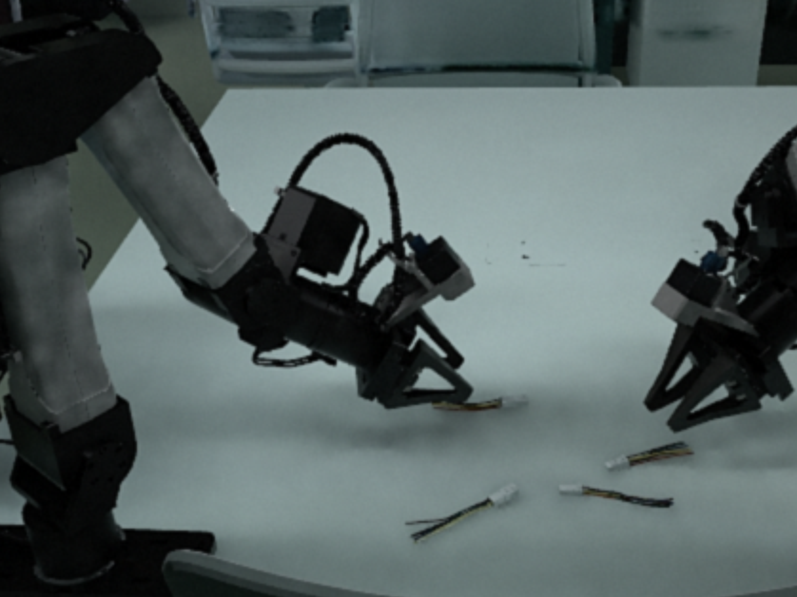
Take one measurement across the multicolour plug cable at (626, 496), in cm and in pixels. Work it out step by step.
Physical size ≈ 9.4 cm
Endpoints: (559, 488), (672, 503)
Size in pixels = √((672 − 559)² + (503 − 488)²) = 114 px
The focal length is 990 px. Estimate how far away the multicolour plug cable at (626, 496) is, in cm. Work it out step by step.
Distance from the camera = focal length × physical size ÷ size in pixels = 990 × 9.4 ÷ 114 = 81.6 cm
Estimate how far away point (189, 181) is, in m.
0.708
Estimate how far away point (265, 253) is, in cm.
77.8
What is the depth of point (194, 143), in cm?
72.5
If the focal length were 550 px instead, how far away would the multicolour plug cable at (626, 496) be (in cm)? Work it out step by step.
Distance from the camera = focal length × physical size ÷ size in pixels = 550 × 9.4 ÷ 114 = 45.4 cm
